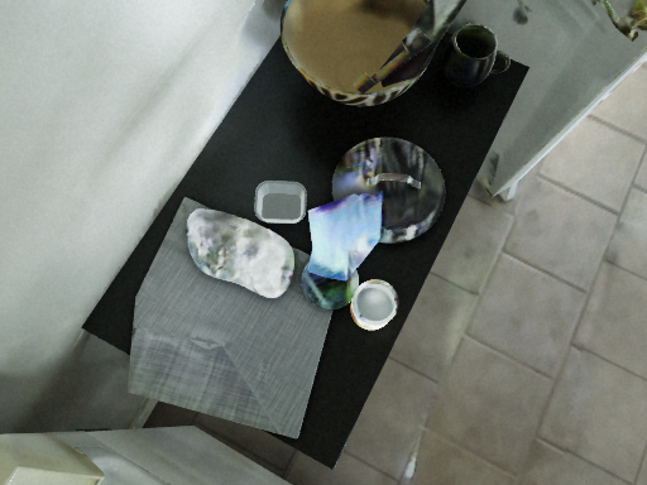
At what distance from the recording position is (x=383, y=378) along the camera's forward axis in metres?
1.723

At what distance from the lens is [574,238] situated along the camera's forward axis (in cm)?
187.5

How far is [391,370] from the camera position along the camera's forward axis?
173.0 cm

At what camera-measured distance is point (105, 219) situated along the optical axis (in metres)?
0.918

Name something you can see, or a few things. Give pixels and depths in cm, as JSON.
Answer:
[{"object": "dark mug", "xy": [478, 46], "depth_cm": 116.7}, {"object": "grey mat", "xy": [212, 321], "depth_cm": 101.4}, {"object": "pot lid", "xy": [411, 182], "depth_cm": 104.3}, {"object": "grey tub", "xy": [283, 197], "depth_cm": 109.5}, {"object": "blue cloth", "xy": [334, 222], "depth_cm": 105.7}]

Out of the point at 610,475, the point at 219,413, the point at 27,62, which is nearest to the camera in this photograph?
the point at 27,62

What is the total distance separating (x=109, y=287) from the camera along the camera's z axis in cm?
103.6

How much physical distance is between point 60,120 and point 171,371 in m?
0.475

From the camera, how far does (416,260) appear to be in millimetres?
1066

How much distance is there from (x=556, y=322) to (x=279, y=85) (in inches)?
46.43

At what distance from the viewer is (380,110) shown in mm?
1161

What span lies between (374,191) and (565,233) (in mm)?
1071

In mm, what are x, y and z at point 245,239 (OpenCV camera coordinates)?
(-142, -6, 1035)

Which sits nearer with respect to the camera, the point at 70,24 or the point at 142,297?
the point at 70,24

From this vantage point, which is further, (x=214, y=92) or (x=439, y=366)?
(x=439, y=366)

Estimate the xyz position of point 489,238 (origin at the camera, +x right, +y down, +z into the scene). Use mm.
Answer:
(547, -15, 1868)

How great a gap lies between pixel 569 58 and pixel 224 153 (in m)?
0.807

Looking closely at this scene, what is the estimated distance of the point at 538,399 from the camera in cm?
171.5
